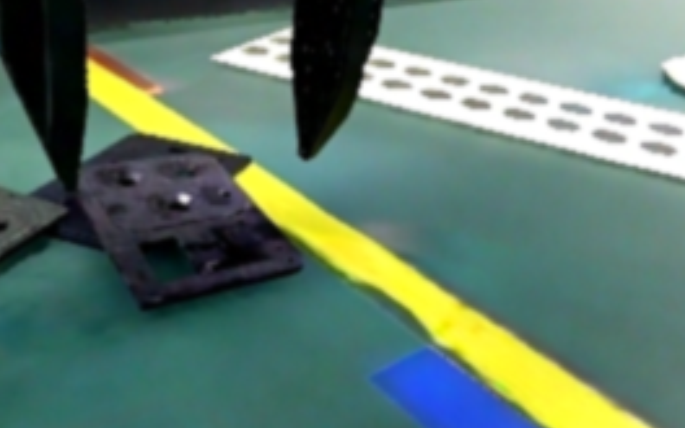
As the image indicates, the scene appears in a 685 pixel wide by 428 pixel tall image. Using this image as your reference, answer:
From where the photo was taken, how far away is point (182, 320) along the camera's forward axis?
0.625 ft

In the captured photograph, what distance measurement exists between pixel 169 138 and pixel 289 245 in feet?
0.291

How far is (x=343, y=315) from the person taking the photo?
197mm

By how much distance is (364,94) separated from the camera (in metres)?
0.342

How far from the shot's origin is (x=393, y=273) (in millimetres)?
215

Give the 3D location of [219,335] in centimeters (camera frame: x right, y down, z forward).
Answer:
(-3.1, 3.1, 18.6)

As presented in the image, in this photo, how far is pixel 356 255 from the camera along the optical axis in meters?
0.223

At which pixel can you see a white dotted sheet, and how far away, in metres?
(538, 102), 0.350 metres

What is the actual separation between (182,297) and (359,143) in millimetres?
126

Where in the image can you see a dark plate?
[234,224]

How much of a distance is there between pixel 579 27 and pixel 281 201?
33.4 cm

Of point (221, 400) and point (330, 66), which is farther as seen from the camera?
point (330, 66)

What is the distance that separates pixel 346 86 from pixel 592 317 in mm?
94

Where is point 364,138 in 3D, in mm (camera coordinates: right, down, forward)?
(9, -31, 302)

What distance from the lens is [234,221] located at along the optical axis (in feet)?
0.743

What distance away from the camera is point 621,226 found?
0.250 m

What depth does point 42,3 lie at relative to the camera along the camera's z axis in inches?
5.96

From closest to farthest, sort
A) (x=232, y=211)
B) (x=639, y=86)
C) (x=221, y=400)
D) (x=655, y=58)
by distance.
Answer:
(x=221, y=400) < (x=232, y=211) < (x=639, y=86) < (x=655, y=58)

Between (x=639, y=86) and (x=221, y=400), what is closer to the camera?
(x=221, y=400)
